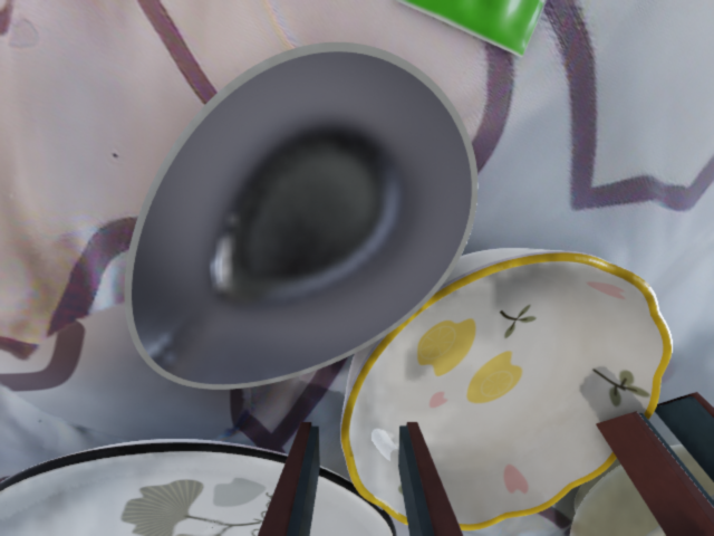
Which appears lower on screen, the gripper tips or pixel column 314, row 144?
the gripper tips

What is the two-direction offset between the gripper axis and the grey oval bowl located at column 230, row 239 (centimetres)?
left: 5.5 centimetres / up: 8.1 centimetres

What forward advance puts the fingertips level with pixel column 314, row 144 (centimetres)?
around 2.3 centimetres

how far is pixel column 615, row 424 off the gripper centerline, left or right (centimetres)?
right: 12.0 centimetres

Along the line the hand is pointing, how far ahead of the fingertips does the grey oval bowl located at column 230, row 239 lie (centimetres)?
around 2.3 centimetres

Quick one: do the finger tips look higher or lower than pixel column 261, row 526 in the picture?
higher

